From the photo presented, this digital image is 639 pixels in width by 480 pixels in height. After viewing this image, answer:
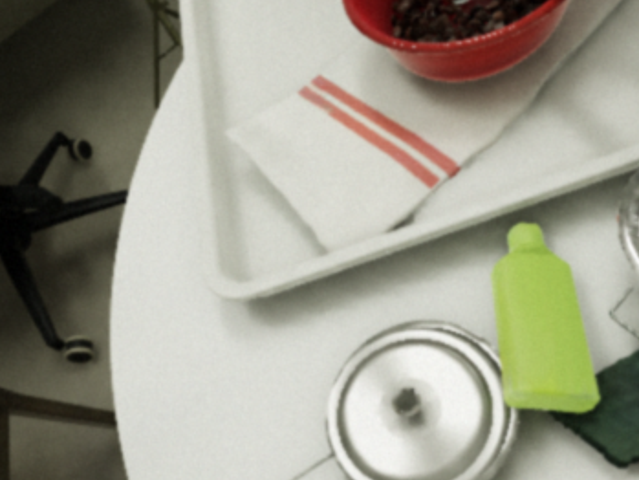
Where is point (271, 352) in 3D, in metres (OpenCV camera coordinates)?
(-0.030, 0.074, 0.365)

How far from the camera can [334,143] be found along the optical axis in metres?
0.416

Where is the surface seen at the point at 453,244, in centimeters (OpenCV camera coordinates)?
(8.5, 0.5, 36.0)

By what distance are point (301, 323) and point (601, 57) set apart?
258 millimetres

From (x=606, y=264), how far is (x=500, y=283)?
0.225 feet

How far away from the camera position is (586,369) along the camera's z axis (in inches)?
10.21

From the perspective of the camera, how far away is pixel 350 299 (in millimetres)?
365

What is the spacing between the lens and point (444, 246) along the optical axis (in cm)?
36.1

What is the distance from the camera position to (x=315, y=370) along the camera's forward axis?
0.347m

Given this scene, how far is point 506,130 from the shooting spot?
1.260 feet

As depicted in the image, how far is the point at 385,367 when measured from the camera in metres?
0.295

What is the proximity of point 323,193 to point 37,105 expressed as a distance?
1894 mm

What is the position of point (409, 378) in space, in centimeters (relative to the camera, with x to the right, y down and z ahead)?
(4.7, 7.2, 28.6)

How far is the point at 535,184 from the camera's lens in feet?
1.068

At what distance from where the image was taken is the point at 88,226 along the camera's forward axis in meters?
1.632
